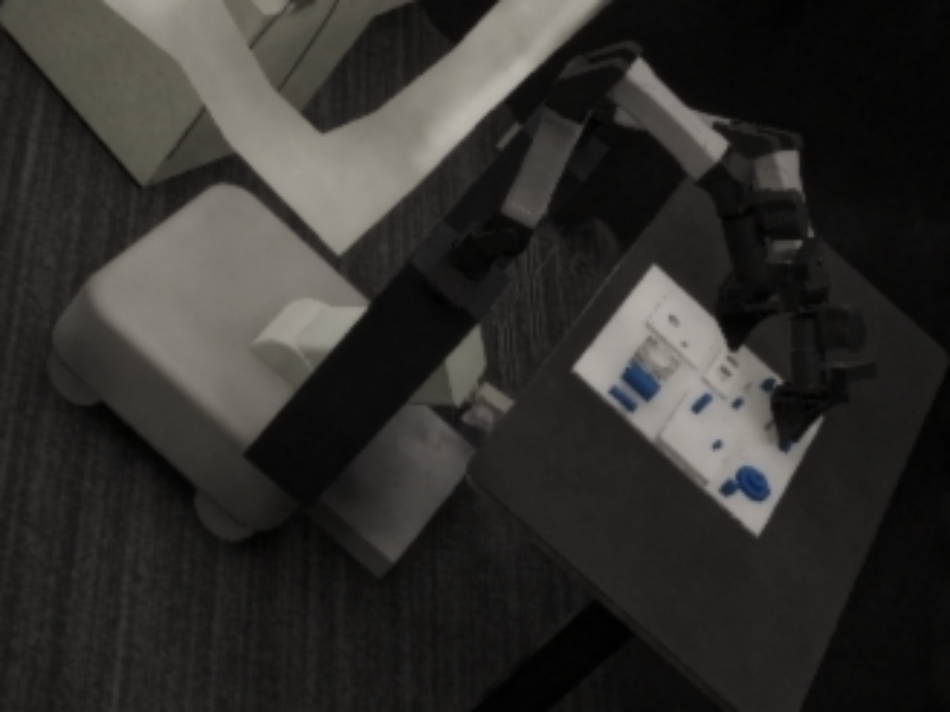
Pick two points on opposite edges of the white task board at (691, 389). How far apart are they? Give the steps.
True size ≈ 38.8 cm
Edges: (611, 316), (790, 479)
Size in the image = √((790 - 611)² + (479 - 316)²) = 242 px
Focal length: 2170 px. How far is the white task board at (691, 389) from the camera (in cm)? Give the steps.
Distance = focal length × true size / size in the image = 2170 × 38.8 / 242 = 347.9 cm
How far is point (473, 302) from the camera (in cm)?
327.9
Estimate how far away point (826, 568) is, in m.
3.384
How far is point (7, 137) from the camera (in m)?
4.034
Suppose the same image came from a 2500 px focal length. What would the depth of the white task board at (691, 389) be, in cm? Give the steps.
Distance = focal length × true size / size in the image = 2500 × 38.8 / 242 = 400.8 cm
